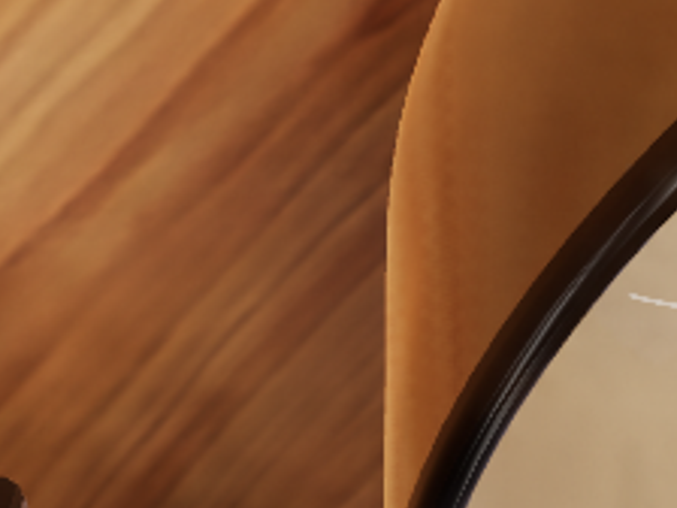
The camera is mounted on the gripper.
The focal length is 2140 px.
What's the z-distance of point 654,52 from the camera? 13.1 cm
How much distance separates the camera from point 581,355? 21.3 cm
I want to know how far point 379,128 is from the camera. 21.0 cm
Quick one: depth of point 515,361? 13.1 cm
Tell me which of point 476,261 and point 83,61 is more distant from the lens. point 83,61
